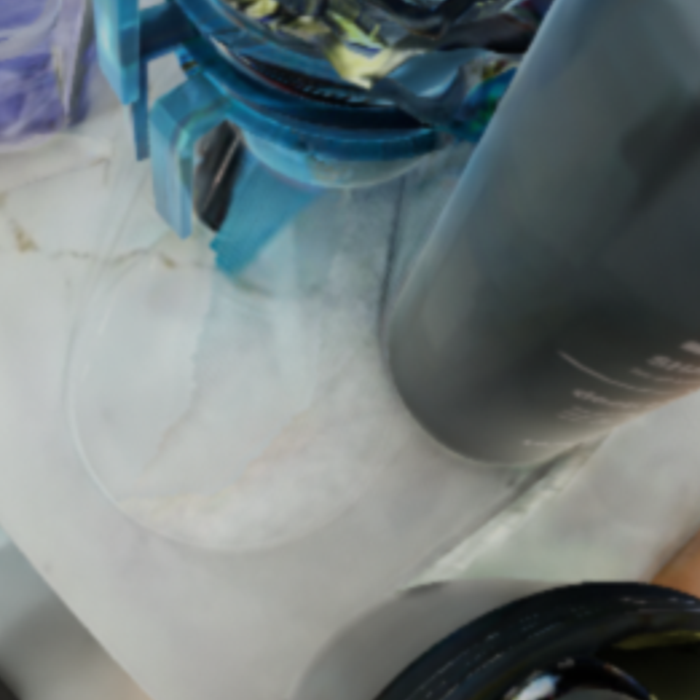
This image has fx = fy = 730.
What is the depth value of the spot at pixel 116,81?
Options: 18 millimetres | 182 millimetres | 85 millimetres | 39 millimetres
182 millimetres
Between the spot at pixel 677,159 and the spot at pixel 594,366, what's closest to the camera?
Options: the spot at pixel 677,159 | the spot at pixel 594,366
the spot at pixel 677,159
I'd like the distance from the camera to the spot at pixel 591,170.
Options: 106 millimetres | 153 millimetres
106 millimetres
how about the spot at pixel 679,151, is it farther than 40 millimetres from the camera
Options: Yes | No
Yes
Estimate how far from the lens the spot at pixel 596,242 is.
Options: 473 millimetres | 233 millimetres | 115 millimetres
115 millimetres
